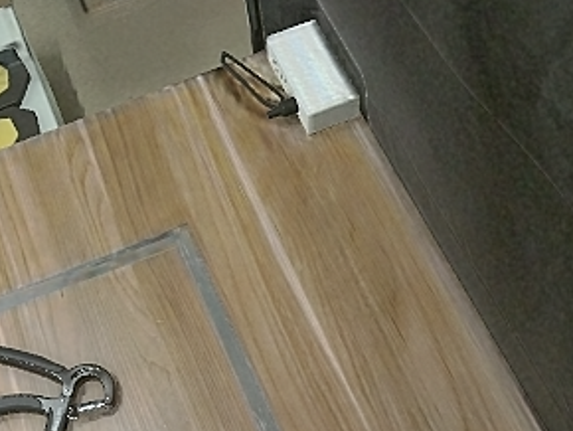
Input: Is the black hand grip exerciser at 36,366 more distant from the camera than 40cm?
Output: yes
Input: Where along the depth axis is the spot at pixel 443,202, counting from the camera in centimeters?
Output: 105.0cm
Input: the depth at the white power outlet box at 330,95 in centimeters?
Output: 119.0cm
